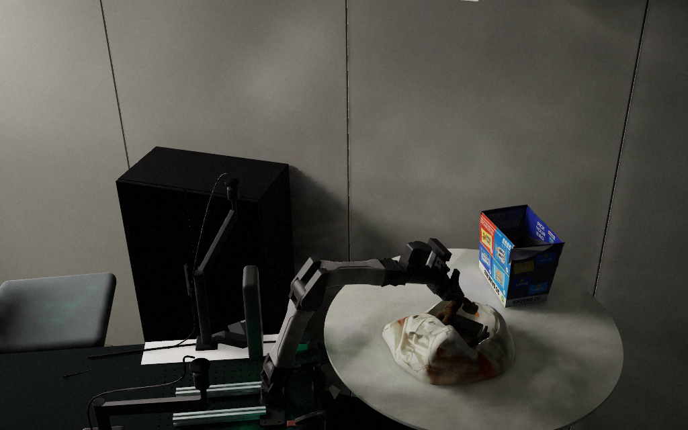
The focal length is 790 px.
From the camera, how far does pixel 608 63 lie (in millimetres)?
2614

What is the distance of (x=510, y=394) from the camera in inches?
87.56

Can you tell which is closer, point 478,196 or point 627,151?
point 627,151

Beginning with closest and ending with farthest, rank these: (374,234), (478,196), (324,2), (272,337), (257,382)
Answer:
1. (257,382)
2. (272,337)
3. (324,2)
4. (478,196)
5. (374,234)

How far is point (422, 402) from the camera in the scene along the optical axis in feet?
7.217

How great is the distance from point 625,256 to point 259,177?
141.1 centimetres

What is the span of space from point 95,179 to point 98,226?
258 mm

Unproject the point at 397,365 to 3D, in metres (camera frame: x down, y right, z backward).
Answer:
(0.443, 0.157, -2.329)

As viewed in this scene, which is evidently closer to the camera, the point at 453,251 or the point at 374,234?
the point at 453,251

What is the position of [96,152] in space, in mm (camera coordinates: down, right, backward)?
(-274, -1081, -3461)

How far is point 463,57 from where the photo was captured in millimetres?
2751

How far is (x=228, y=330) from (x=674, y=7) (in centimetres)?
205.7

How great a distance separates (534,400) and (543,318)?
0.378 metres

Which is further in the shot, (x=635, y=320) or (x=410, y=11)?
(x=635, y=320)

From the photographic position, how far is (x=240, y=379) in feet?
7.860

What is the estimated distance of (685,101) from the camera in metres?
2.600

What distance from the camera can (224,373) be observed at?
2.419m

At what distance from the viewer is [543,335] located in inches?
96.12

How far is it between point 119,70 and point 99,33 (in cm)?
16.1

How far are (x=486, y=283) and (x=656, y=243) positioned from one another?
0.694m

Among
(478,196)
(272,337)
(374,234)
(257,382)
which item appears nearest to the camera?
(257,382)

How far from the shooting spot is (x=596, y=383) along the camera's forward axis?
2.256m

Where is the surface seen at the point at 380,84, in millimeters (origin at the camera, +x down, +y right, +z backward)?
(-475, 134, -2897)
